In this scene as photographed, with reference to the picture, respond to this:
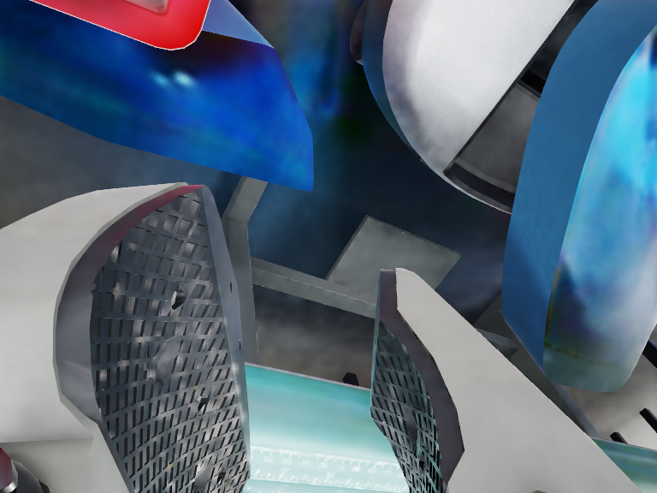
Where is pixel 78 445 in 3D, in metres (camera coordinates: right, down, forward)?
(-0.020, 0.016, 0.035)

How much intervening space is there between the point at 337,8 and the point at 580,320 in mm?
612

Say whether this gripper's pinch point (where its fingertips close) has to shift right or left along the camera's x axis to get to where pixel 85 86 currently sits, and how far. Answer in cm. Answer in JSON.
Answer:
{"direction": "left", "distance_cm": 19.8}

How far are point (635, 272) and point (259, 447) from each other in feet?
1.274

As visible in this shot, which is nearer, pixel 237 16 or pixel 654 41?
pixel 654 41

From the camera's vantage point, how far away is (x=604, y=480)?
0.043 m

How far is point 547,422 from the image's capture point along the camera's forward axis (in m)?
0.048

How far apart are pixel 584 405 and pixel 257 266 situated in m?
1.496

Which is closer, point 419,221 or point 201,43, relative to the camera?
point 201,43

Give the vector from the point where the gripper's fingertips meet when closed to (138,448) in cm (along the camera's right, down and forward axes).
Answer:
(-1.5, 1.2, -4.0)

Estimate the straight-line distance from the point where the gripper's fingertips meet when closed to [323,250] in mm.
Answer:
943

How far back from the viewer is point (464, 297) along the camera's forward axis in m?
1.209

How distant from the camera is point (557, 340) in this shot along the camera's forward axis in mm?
430

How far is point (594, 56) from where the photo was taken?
0.382 metres

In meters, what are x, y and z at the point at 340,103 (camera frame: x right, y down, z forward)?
(0.022, -0.270, 0.839)

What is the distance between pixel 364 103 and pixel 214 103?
1.584 feet

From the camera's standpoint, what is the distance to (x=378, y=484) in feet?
0.784

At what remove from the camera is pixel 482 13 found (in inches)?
18.37

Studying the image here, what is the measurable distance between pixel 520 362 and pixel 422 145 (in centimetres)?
74.7

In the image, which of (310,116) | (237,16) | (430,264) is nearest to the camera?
(237,16)

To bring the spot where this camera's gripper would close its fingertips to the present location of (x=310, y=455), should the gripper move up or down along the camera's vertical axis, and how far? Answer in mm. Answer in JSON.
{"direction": "down", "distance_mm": 93}

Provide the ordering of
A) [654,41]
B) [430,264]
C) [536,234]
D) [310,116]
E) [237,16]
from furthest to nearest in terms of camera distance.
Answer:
[430,264]
[310,116]
[237,16]
[536,234]
[654,41]

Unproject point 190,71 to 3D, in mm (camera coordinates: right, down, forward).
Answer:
(-123, -156, 398)

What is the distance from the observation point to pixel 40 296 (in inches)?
1.37

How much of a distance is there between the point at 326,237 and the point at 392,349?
0.948 meters

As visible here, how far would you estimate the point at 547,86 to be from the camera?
1.375 feet

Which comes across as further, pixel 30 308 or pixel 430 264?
pixel 430 264
